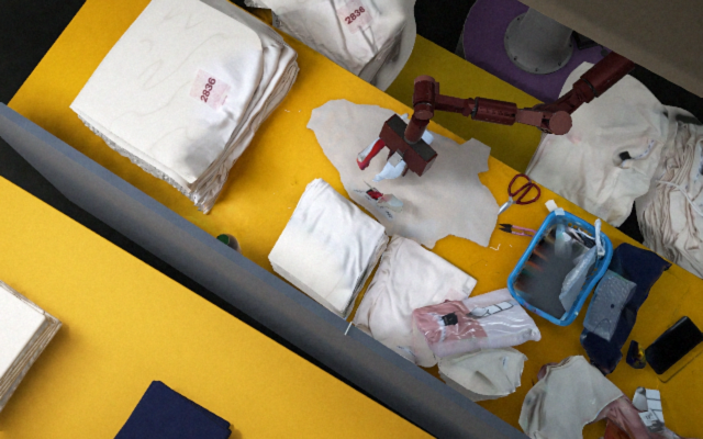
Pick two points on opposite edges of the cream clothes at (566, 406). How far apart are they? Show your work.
Actual span ≈ 15.9 cm
Edge pixels: (539, 380), (585, 423)
Span in pixels = √((585 - 539)² + (423 - 380)²) = 63 px
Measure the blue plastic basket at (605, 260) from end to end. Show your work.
Actual span ≈ 30.2 cm
Edge pixels: (537, 313), (584, 219)
Span in pixels = √((584 - 537)² + (313 - 219)²) = 105 px
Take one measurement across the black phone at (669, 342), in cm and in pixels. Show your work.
Actual span ≈ 8.5 cm
Edge pixels: (662, 333), (683, 357)
Span in pixels = √((683 - 662)² + (357 - 333)²) = 32 px
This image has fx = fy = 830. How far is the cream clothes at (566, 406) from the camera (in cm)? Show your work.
Depth = focal length × actual span / span in pixels = 830 × 15.9 / 63 = 209.5 cm
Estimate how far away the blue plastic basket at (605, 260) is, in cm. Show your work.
Depth = focal length × actual span / span in pixels = 830 × 30.2 / 105 = 238.7 cm
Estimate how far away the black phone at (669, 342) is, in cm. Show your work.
Depth = focal length × actual span / span in pixels = 830 × 8.5 / 32 = 220.5 cm
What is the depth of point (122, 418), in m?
2.23
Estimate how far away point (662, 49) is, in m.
0.81
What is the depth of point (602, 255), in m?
2.30
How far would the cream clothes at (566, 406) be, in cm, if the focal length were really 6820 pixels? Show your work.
Depth = focal length × actual span / span in pixels = 6820 × 15.9 / 63 = 1721.2 cm
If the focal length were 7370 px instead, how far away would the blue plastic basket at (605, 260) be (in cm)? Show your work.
Depth = focal length × actual span / span in pixels = 7370 × 30.2 / 105 = 2119.8 cm
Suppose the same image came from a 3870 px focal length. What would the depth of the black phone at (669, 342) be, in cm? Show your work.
Depth = focal length × actual span / span in pixels = 3870 × 8.5 / 32 = 1028.0 cm
